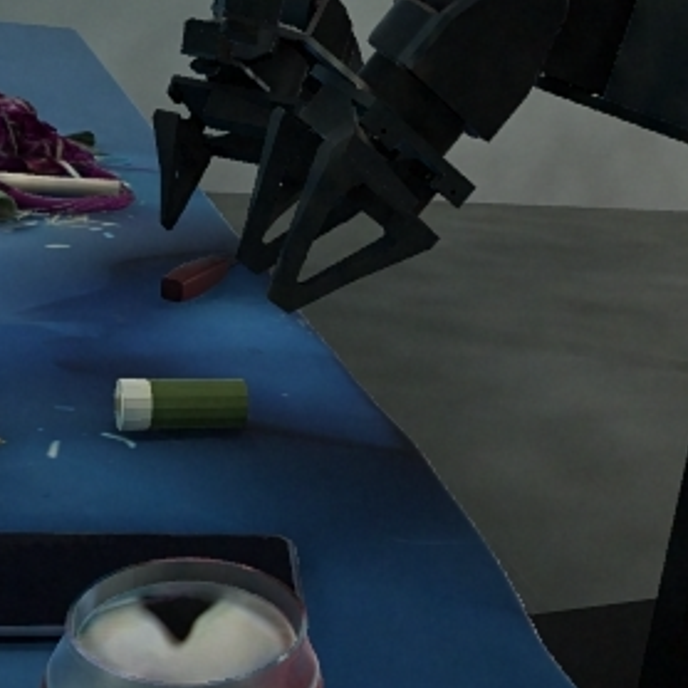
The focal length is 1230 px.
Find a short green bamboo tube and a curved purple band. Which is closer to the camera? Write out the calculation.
Short green bamboo tube: pixel (189, 404), depth ≈ 64.2 cm
Curved purple band: pixel (82, 206), depth ≈ 100.2 cm
Comparison: 64.2 < 100.2
Closer: short green bamboo tube
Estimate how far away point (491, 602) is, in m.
0.538
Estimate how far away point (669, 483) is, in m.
2.545
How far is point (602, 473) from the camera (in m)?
2.541
